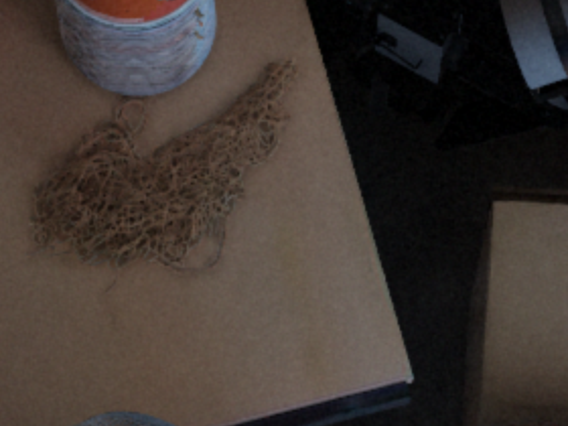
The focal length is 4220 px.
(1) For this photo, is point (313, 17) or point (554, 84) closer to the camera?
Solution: Point (554, 84) is closest.
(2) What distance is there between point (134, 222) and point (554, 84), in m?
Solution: Somewhere around 0.57 m.
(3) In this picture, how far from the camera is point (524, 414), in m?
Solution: It's about 4.57 m away.
